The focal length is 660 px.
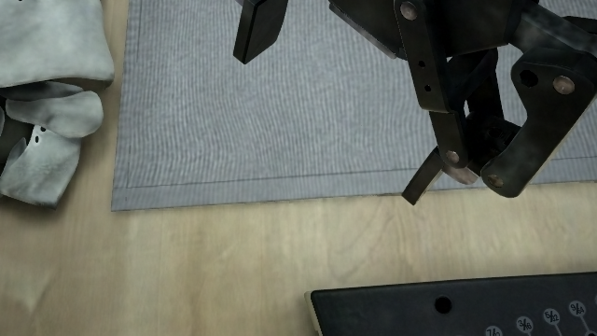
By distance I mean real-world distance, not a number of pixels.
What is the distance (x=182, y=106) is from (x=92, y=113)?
0.192ft

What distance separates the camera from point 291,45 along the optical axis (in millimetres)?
468

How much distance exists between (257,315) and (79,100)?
0.182 m

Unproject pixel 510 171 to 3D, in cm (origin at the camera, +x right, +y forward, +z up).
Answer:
(6.8, 21.2, -0.1)

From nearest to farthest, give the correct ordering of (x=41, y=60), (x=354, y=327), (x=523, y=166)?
(x=523, y=166) < (x=354, y=327) < (x=41, y=60)

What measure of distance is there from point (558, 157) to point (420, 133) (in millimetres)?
87

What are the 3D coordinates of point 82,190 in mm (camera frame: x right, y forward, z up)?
(-142, 437, -15)

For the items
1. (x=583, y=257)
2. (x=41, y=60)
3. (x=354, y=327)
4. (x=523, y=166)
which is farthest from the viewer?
(x=41, y=60)

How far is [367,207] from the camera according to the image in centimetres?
41.6

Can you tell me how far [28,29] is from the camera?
16.85 inches

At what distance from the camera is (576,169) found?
0.412 metres

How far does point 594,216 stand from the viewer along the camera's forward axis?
0.401 m

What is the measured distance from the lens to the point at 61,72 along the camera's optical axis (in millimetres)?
425

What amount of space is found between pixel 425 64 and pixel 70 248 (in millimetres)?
295

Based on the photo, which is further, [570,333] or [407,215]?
[407,215]

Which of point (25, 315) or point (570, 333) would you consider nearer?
point (570, 333)

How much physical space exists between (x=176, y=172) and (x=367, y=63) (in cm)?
14.8

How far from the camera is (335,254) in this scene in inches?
15.94

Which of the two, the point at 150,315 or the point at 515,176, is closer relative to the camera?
the point at 515,176

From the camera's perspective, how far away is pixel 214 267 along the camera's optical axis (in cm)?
40.8

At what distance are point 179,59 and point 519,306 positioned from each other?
277 millimetres

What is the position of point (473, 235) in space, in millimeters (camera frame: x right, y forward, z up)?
(106, 403, -41)

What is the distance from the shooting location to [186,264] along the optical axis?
0.410 meters
